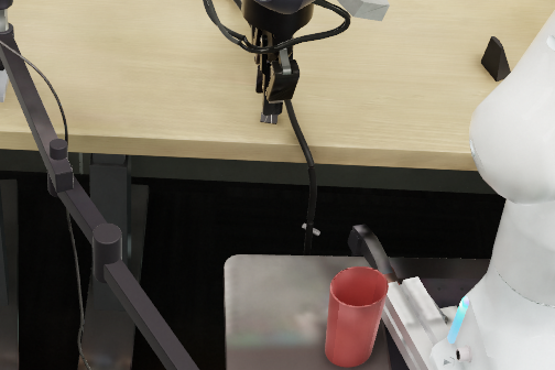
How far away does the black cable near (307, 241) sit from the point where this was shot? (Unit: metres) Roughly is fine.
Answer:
1.5
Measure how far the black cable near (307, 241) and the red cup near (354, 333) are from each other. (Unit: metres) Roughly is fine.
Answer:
0.2
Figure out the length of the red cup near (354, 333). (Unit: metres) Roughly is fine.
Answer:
0.1
